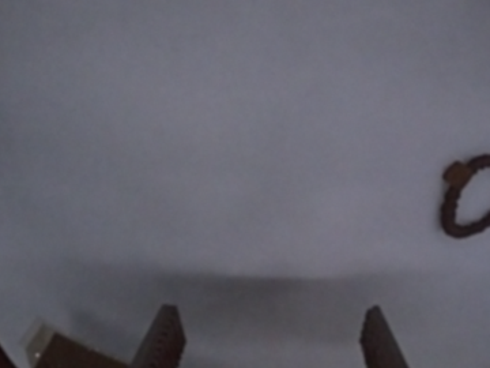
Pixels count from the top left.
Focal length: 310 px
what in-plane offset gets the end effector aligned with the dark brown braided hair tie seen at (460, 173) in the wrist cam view right by 4.2 inches; up by 2.1 inches
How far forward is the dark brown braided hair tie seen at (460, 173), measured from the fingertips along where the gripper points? 2.0 inches
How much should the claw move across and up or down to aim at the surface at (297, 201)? right by 0.5 inches; up by 1.5 inches
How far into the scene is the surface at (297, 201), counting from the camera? 6.4 inches
